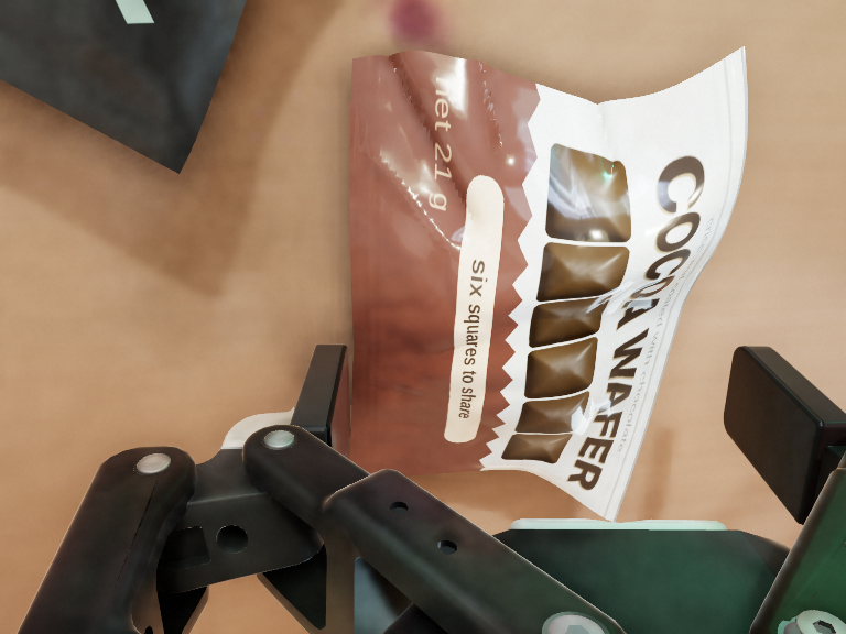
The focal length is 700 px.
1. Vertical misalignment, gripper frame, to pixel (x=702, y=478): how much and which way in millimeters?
Just 54 millimetres down.
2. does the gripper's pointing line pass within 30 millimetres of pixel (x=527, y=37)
no
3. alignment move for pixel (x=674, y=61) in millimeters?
32 millimetres to the right and 66 millimetres up, then it's aligned.
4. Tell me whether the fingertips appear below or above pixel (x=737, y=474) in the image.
The fingertips appear above pixel (x=737, y=474) in the image.
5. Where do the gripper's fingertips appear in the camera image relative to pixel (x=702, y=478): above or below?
The gripper's fingertips appear above pixel (x=702, y=478) in the camera image.
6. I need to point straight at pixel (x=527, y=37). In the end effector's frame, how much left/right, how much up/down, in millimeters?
The alignment correction needed for pixel (x=527, y=37) in gripper coordinates is 4 millimetres to the left and 72 millimetres up.
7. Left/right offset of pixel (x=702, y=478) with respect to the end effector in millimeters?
Something like 60 millimetres to the right.
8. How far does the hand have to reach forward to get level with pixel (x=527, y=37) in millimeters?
7 millimetres forward.
